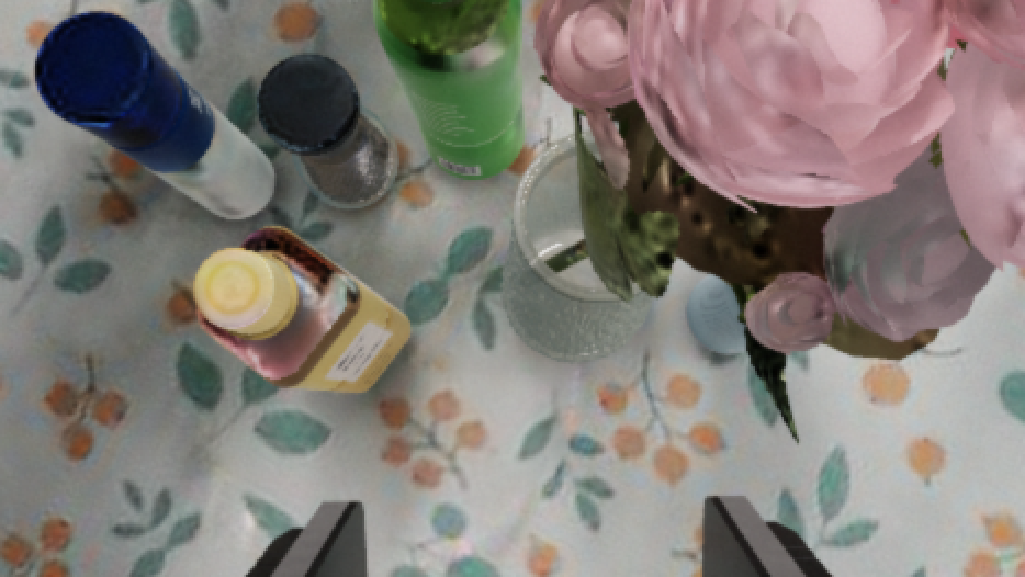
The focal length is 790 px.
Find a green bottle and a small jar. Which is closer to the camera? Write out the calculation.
Green bottle: at (477, 115), depth ≈ 38.3 cm
Small jar: at (339, 176), depth ≈ 43.7 cm
Compare the depths: 38.3 < 43.7
Answer: green bottle
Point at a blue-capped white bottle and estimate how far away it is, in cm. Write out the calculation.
Location: (240, 187)
Edge pixels: (178, 190), (230, 121)
Apparent span = √((230 − 178)² + (190 − 121)²) = 86 px
Physical span ≈ 4.7 cm
Distance from the camera = focal length × physical span ÷ apparent span = 790 × 4.7 ÷ 86 = 43.2 cm
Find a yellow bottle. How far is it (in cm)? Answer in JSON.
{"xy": [367, 334], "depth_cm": 38.1}
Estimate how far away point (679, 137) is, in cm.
15.7
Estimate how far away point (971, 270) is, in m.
0.194
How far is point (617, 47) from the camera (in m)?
0.204
